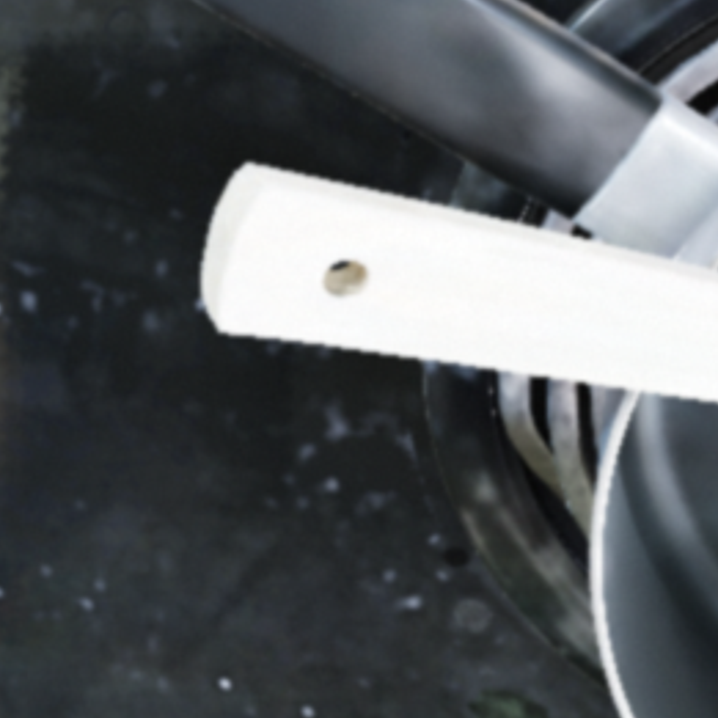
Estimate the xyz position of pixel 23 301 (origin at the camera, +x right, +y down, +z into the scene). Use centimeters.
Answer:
(-9.6, -1.6, 40.0)

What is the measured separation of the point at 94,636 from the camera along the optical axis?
17.24 inches

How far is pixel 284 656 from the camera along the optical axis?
0.427 m

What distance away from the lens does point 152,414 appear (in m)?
0.405

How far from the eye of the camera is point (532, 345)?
240mm

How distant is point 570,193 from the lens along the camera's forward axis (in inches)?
10.88

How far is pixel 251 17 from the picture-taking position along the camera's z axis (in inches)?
9.98

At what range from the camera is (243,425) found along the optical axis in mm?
401

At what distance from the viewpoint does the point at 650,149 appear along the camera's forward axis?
0.891 feet

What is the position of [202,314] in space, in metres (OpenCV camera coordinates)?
(-0.044, -0.012, 0.391)

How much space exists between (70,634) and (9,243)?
12.8 cm

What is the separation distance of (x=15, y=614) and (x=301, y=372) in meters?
0.130

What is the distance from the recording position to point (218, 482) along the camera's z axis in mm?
410

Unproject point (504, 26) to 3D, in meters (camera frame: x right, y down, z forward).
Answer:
(0.025, -0.059, 0.257)
